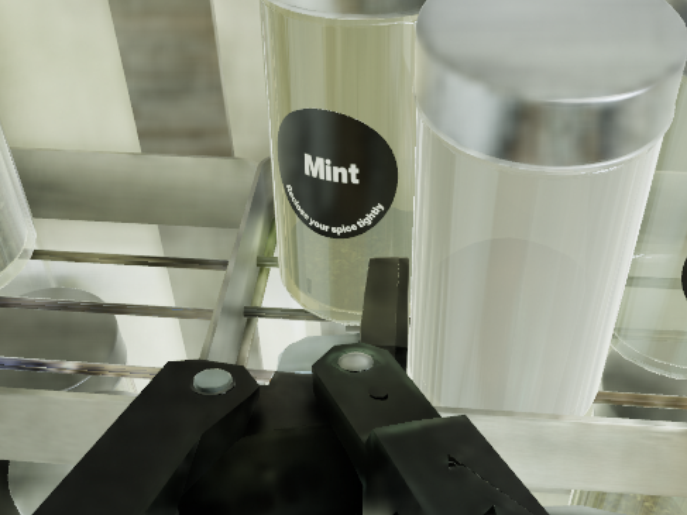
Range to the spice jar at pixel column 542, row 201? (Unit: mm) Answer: 148 millimeters
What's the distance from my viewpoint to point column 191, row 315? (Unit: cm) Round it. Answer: 23 centimeters
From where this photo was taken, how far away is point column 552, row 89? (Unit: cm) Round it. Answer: 14 centimeters
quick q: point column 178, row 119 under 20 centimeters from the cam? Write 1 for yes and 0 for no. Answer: 0
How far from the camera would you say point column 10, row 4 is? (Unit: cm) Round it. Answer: 23 centimeters
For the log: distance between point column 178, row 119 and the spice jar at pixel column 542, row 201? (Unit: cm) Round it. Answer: 13 centimeters
